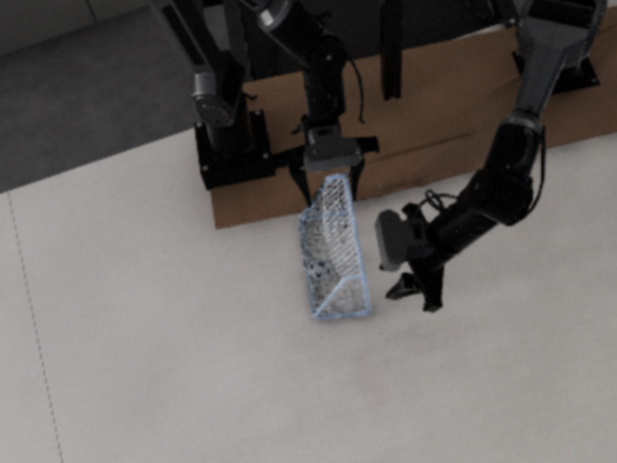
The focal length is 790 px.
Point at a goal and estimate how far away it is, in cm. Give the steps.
Position in the image: (304, 254)
Edges: (322, 184), (342, 317)
Size in pixels = √((342 − 322)² + (317 − 184)²) = 134 px
True size ≈ 21.0 cm
Distance = focal length × true size / size in pixels = 790 × 21.0 / 134 = 123.8 cm
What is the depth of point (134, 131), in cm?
243.7
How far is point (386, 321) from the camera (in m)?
1.235
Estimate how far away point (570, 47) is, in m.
0.989
